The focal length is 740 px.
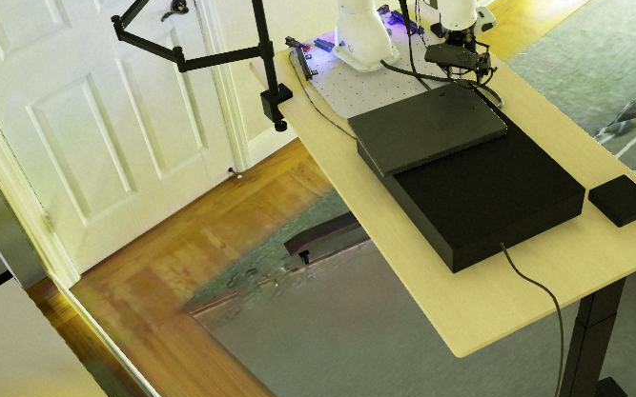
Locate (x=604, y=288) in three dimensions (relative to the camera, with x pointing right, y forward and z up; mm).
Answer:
(687, 1779, -217)

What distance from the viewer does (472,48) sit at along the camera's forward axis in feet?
6.092

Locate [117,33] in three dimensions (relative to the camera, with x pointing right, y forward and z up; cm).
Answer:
(-57.7, 215.0, 47.6)

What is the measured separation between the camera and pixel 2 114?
2417 millimetres

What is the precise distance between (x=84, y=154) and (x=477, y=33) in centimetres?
154.8

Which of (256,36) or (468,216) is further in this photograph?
(256,36)

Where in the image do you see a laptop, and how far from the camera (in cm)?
(444,120), 187.7 cm

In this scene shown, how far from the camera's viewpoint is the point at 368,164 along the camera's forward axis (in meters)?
1.942

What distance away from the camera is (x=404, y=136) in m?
1.853

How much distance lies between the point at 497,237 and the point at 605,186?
12.75 inches

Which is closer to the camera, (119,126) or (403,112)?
(403,112)

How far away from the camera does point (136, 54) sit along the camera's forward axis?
8.712ft

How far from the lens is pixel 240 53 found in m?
2.062

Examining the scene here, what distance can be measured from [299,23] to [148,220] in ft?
3.403

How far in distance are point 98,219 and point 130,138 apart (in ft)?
1.162

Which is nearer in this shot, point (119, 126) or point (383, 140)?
point (383, 140)

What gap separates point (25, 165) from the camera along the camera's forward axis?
2.568m

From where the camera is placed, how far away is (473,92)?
1940 millimetres
